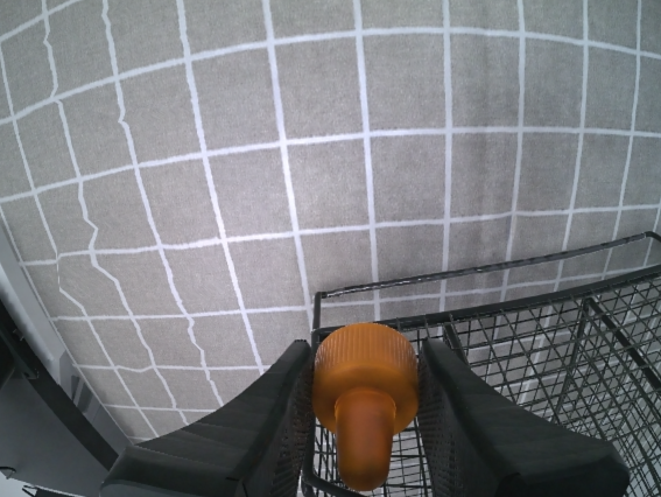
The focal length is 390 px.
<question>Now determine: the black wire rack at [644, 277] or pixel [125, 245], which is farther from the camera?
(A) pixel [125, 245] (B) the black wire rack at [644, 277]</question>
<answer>A</answer>
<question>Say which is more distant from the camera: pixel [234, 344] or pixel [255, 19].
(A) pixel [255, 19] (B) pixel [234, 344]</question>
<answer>B</answer>
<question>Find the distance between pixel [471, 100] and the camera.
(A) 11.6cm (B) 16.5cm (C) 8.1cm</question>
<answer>B</answer>
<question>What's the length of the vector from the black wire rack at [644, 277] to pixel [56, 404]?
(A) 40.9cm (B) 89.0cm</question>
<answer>A</answer>
